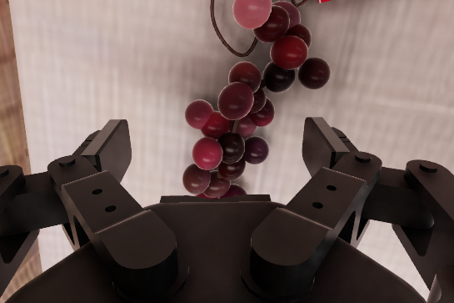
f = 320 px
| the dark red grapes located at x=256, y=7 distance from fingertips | 0.06 metres |
